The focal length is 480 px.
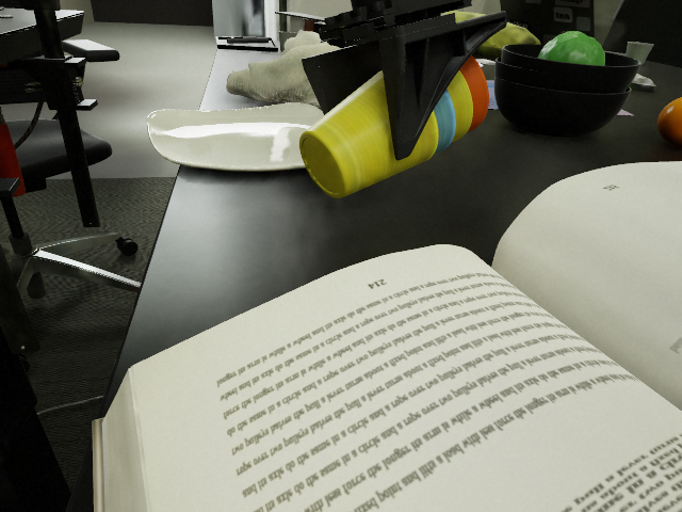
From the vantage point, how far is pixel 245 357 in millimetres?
176

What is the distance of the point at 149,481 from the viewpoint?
0.146 meters

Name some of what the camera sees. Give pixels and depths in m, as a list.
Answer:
- lowest black bowl (568, 121): 0.580 m
- orange cup (474, 82): 0.368 m
- rolling chair (21, 250): 1.342 m
- white plate (254, 134): 0.546 m

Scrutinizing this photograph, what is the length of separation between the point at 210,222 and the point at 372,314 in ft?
0.698

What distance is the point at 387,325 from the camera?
0.175 metres

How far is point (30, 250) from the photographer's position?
4.464ft

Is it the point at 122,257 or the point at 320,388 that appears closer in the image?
the point at 320,388

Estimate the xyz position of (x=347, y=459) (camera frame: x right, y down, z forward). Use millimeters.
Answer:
(2, 57, 136)

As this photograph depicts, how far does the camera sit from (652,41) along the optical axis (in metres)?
1.736

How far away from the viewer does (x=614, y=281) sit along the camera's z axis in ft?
0.643

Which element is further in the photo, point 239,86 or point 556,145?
point 239,86

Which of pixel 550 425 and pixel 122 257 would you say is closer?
pixel 550 425

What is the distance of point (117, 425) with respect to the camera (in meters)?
0.180

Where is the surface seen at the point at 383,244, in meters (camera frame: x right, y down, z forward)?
(0.030, -0.008, 0.342)

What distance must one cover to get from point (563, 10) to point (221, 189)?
50.35 inches

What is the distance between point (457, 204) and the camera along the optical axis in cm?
41.2

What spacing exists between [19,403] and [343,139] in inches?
18.27

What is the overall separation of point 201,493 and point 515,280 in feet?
0.540
